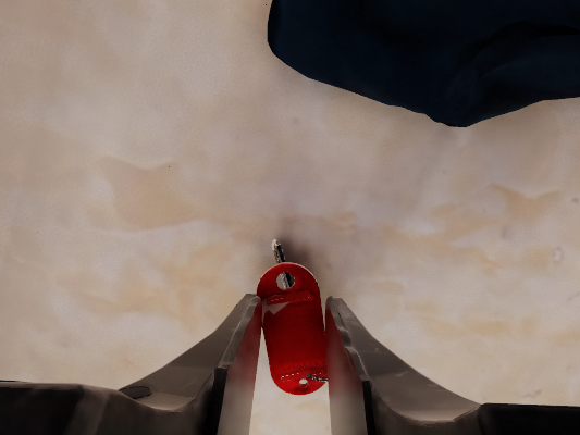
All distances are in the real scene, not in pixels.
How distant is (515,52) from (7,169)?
0.180 m

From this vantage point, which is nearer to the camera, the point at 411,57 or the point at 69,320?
the point at 411,57

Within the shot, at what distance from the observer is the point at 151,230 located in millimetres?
170

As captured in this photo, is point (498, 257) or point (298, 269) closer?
point (298, 269)

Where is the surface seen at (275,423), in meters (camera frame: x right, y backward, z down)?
(-0.007, -0.199, 0.099)

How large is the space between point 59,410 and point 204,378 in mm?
49

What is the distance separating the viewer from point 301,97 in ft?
0.497

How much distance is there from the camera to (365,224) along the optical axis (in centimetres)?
16.6

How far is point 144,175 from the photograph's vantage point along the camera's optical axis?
163 millimetres

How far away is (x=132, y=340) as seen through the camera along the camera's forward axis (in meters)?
0.187

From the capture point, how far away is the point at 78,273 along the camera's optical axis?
0.178 meters

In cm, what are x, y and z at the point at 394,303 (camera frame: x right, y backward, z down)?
(4.5, -17.6, 3.7)

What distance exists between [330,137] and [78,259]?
11.6cm

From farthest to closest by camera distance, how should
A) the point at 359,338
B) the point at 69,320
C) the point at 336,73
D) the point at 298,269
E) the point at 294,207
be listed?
the point at 69,320 → the point at 294,207 → the point at 298,269 → the point at 336,73 → the point at 359,338

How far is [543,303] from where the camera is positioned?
0.568 feet

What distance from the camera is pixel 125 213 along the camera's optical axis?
16.9cm

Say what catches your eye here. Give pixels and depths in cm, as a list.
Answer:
- red key tag (300,308): 14.5 cm

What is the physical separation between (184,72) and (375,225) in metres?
0.093
